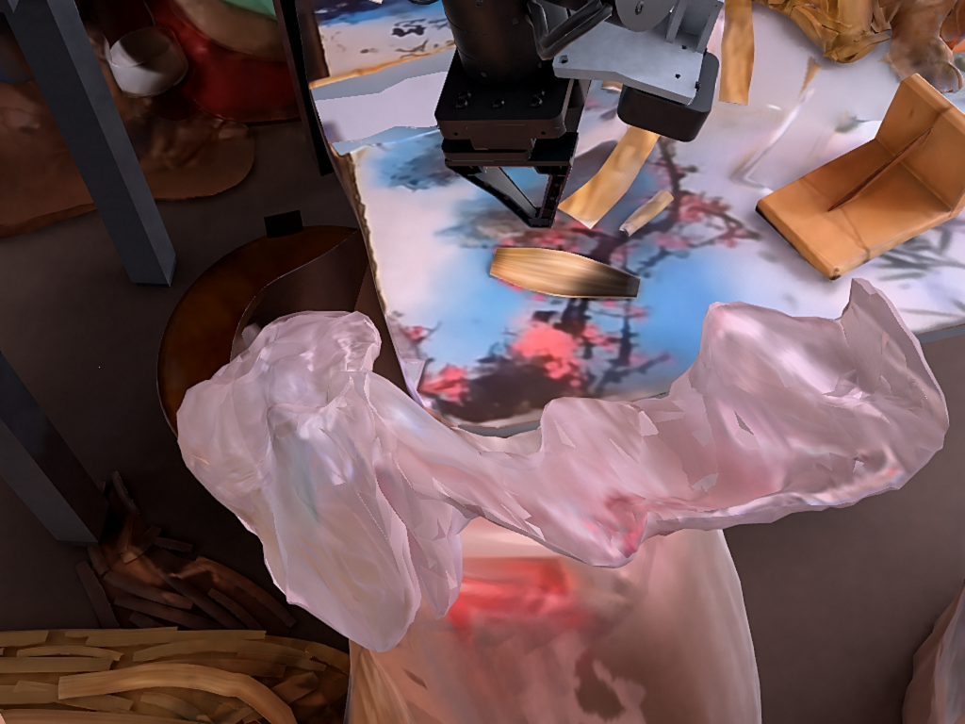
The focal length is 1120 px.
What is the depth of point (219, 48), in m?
1.371
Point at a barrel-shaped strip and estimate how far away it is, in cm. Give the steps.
Pixel: (534, 269)
Endpoints: (492, 260), (637, 289)
Size in the image = √((637 − 492)² + (289 − 260)²) = 148 px
Physical size ≈ 9.2 cm
Depth = focal length × physical size ÷ size in the image = 1120 × 9.2 ÷ 148 = 69.6 cm
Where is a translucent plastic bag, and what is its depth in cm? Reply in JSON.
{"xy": [846, 422], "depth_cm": 62.1}
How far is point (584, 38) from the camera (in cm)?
54.3
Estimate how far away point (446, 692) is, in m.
0.630
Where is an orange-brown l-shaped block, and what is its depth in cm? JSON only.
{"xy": [857, 218], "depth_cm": 70.1}
